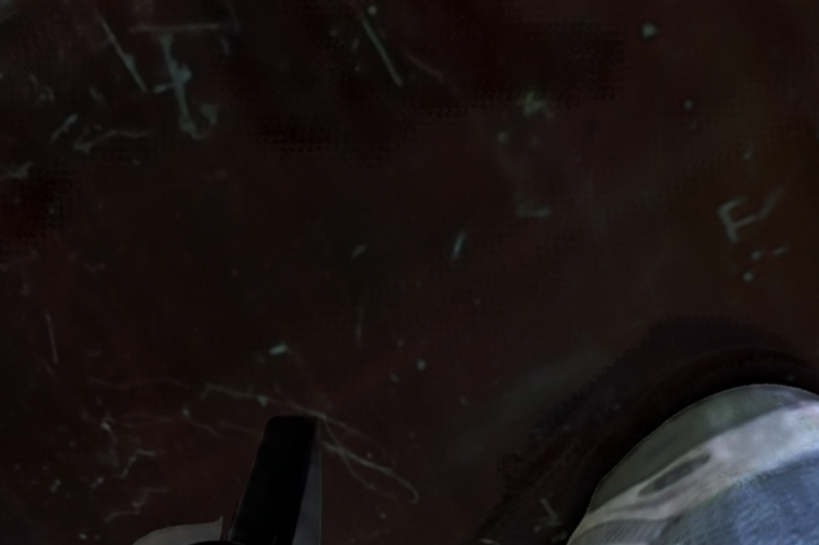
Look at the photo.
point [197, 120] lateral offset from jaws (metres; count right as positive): -0.09
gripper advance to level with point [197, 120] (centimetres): 16
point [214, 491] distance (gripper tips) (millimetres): 210
